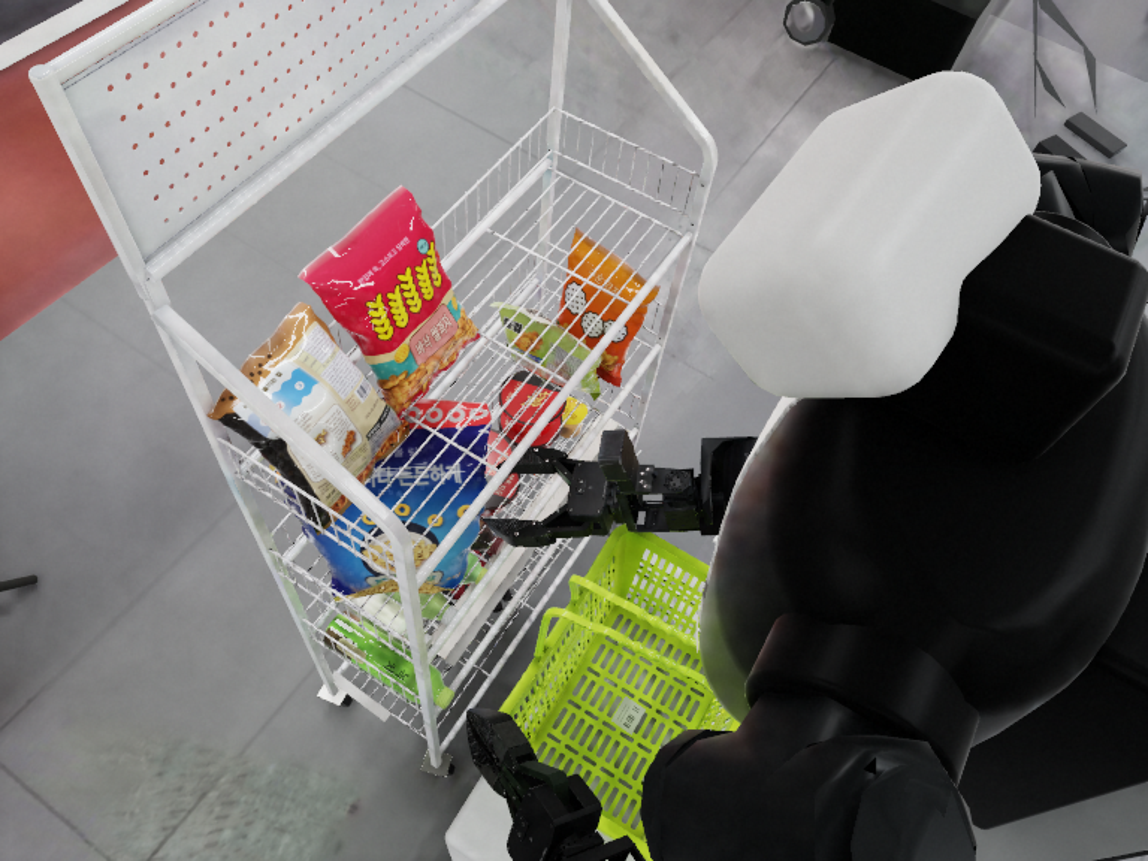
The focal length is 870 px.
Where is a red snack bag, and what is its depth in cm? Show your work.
Position in the image: (411, 328)
Edges: (349, 335), (443, 270)
Span in the image = √((443 − 349)² + (335 − 270)²) = 114 px
Real span ≈ 14.2 cm
Depth = focal length × real span / span in the image = 870 × 14.2 / 114 = 108.4 cm
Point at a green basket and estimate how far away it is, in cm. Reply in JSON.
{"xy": [619, 549], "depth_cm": 117.3}
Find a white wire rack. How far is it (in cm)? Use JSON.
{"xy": [144, 250], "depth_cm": 71.1}
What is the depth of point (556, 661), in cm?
111.4
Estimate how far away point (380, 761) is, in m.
1.717
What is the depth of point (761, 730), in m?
0.402
